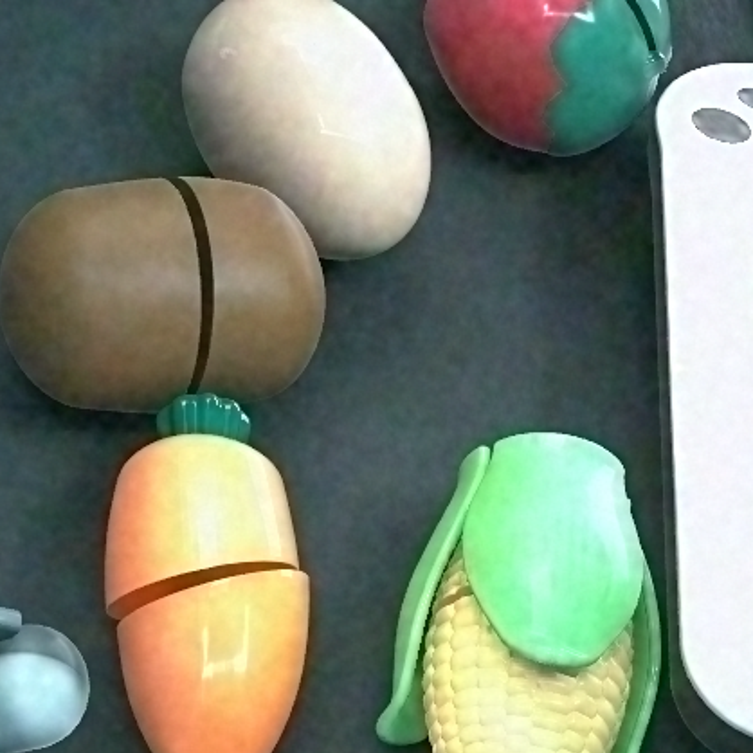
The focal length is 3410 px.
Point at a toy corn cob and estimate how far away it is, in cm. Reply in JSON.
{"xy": [566, 593], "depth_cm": 61.1}
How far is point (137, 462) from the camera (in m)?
0.617
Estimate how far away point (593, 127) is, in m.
0.705
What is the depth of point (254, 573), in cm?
60.6
